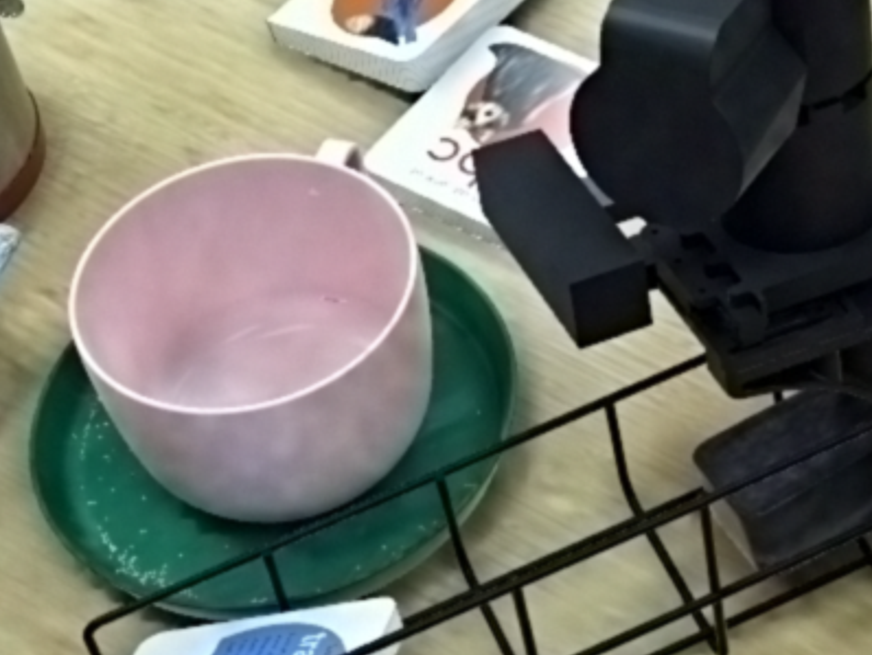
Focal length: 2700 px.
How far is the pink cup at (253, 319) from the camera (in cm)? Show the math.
Actual span ≈ 14.1 cm
Endpoints: (202, 164), (319, 514)
Apparent span = √((319 − 202)² + (514 − 164)²) = 369 px
Depth = focal length × actual span ÷ apparent span = 2700 × 14.1 ÷ 369 = 103.2 cm
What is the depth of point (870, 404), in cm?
96.6
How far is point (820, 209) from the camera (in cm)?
87.7
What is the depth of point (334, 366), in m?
1.052
